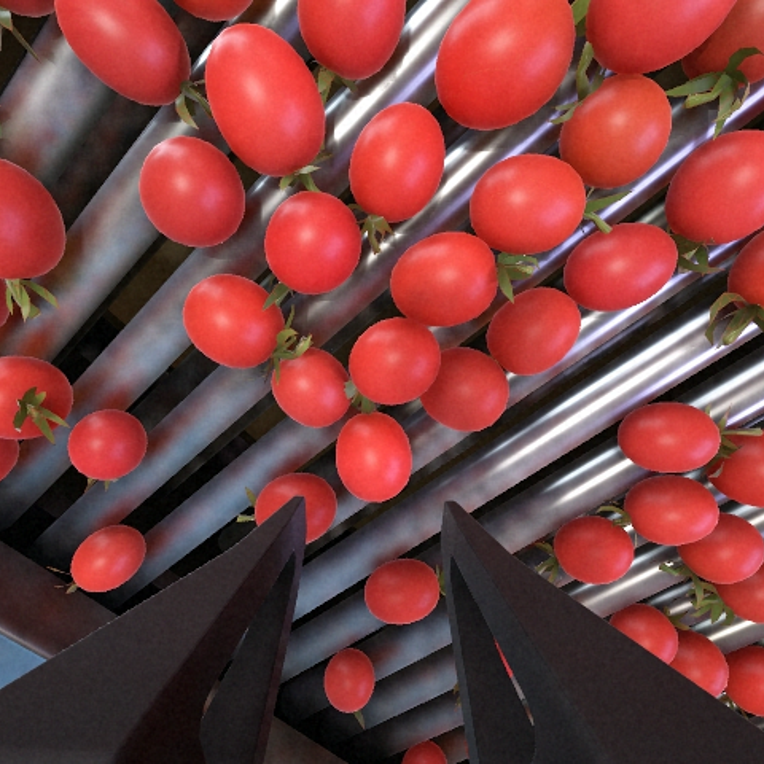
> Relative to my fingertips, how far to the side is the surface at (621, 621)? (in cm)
right 11.3
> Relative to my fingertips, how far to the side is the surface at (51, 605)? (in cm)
left 13.4
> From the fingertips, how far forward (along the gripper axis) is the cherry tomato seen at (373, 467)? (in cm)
1.8
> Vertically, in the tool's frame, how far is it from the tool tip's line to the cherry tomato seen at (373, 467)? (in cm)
up 0.4
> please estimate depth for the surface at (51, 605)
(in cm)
16.4
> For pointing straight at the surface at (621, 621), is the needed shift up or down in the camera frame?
down
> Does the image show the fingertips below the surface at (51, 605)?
no
